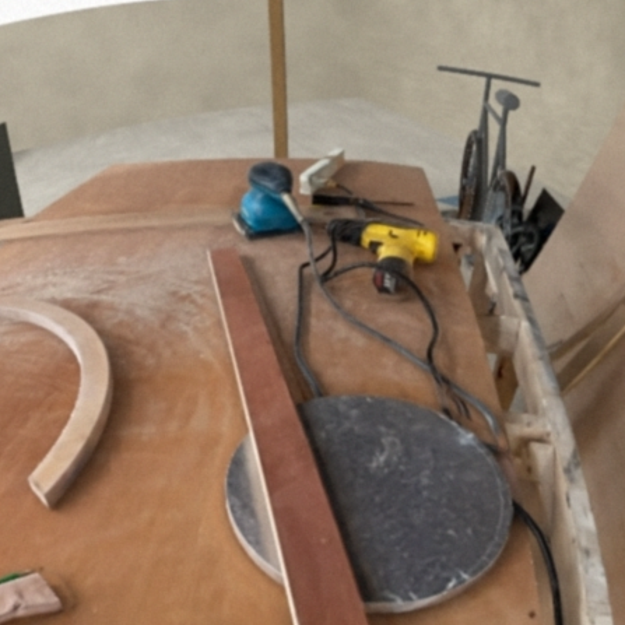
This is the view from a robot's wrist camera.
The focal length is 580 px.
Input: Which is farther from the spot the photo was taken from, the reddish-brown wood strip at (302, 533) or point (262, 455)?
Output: point (262, 455)
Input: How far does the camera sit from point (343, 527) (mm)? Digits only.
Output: 442
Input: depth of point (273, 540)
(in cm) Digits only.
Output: 42.7
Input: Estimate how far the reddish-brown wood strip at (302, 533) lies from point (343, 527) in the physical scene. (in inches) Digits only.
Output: 1.8
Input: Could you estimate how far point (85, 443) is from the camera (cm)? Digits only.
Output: 51.2
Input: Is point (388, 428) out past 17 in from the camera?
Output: yes
